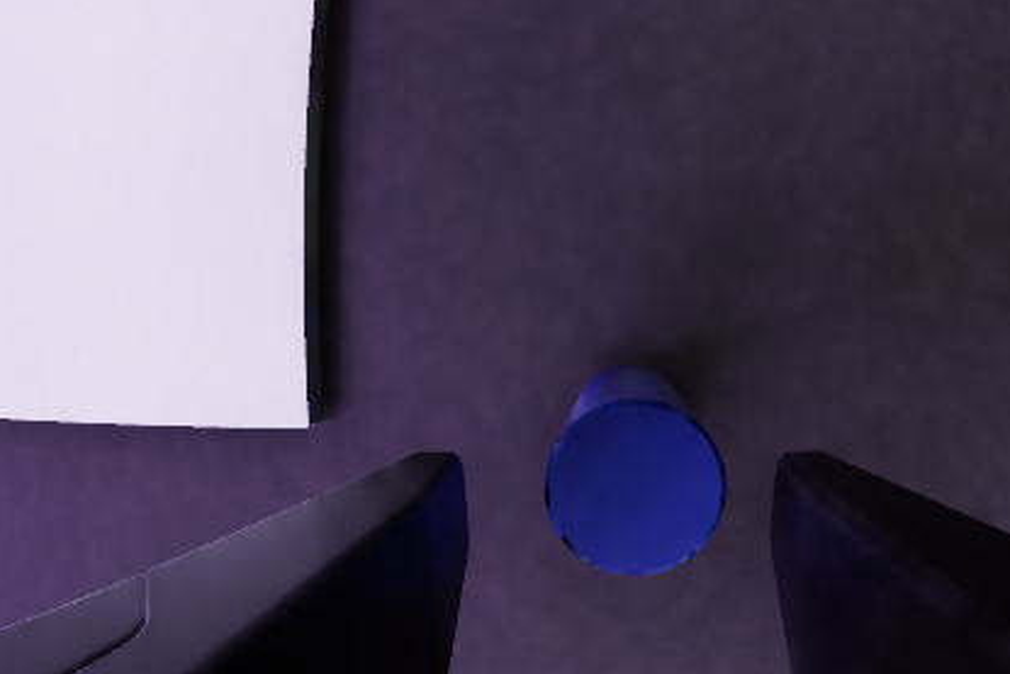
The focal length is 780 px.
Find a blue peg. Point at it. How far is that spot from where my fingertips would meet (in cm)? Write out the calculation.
Where the fingertips would meet: at (619, 508), depth ≈ 7.3 cm
Blue peg: at (633, 439), depth ≈ 6.6 cm
Forward = object depth - fingertip depth = 6.6 - 7.3 = -0.7 cm
Right of the fingertips ≈ 0.1 cm
Down from the fingertips ≈ -0.8 cm
Distance = √(forward² + right² + down²) = √((-0.7)² + 0.1² + (-0.8)²) = 1.1 cm
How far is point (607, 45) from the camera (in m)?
0.115
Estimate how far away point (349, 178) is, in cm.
11.5
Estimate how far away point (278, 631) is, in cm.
3.5
